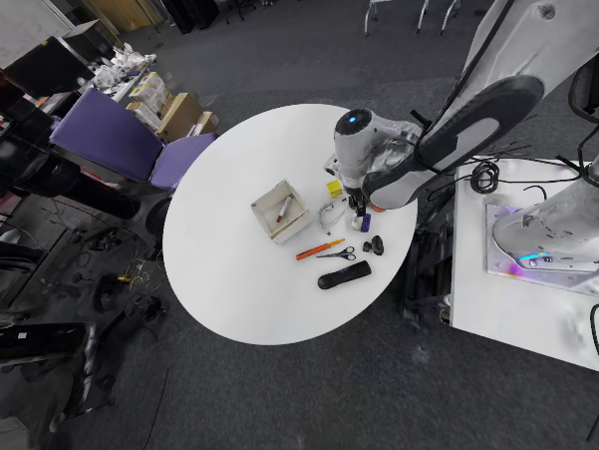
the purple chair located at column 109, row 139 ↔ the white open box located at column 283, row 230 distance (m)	1.450
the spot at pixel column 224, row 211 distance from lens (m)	0.944
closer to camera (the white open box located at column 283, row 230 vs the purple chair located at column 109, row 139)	white open box
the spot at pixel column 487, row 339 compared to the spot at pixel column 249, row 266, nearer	spot at pixel column 249, row 266
